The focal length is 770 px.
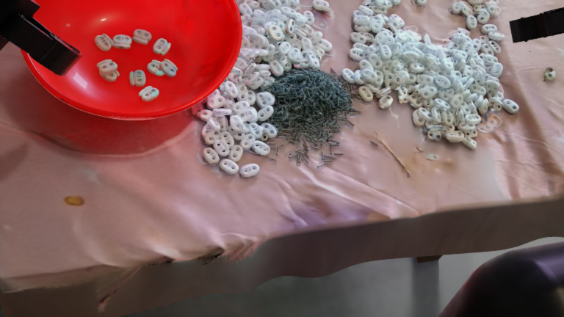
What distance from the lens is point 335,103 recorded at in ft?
3.196

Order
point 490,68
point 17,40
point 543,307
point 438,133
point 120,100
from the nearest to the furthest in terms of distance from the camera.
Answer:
point 543,307, point 17,40, point 120,100, point 438,133, point 490,68

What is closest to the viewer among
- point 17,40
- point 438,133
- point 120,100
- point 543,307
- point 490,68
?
point 543,307

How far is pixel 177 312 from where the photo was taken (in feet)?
5.098

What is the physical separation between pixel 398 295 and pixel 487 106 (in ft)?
2.422

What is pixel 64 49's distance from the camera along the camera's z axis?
71.7cm

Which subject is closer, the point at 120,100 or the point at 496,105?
the point at 120,100

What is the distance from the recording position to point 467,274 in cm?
171.4

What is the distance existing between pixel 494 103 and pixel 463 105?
49mm

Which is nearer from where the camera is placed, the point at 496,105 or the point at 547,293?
the point at 547,293

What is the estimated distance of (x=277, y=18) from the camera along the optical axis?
1.017m

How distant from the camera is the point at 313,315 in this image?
63.11 inches

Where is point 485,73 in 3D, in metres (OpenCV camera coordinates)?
(0.275, -0.115, 1.043)

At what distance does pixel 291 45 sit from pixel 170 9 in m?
0.163

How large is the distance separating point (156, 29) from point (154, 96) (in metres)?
0.109

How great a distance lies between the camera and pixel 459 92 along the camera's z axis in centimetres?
99.9

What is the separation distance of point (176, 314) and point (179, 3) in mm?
765

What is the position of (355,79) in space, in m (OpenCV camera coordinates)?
(0.095, -0.102, 0.998)

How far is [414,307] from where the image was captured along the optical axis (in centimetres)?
165.2

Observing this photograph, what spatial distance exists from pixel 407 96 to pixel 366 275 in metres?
0.741

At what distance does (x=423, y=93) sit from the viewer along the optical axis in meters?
1.000

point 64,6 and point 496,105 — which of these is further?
point 496,105

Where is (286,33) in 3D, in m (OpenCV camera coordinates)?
(0.006, -0.162, 1.000)
